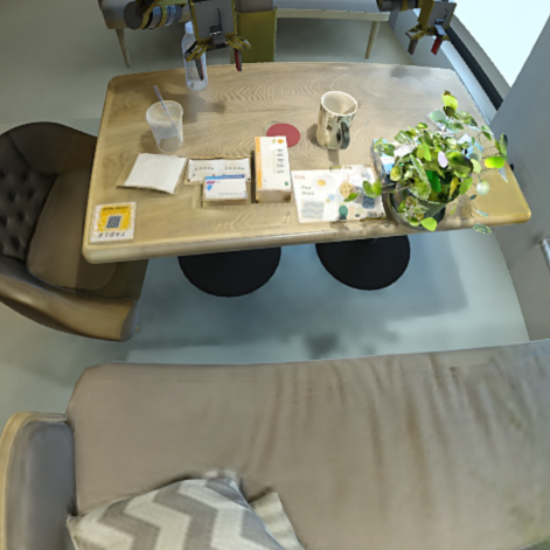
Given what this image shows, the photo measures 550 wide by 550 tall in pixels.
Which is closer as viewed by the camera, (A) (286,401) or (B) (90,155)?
(A) (286,401)

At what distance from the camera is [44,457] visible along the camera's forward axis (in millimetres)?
716

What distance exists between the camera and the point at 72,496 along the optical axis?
759mm

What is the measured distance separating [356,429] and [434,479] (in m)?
0.252

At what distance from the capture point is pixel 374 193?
75.2cm

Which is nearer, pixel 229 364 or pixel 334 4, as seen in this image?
pixel 229 364

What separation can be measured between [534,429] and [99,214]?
1293 mm

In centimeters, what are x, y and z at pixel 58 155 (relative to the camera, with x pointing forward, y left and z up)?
(113.2, 71.0, 38.8)

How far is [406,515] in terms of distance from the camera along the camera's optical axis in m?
0.821

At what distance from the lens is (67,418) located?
2.824 feet

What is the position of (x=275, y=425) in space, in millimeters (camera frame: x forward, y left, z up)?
(923, -4, -367)

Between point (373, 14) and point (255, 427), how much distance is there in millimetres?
2171

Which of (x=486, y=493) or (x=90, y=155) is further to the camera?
(x=90, y=155)

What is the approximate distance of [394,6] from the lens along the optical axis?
1.011 meters

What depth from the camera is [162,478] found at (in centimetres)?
82.4

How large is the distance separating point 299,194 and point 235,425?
573 mm

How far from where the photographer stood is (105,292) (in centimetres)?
105.5
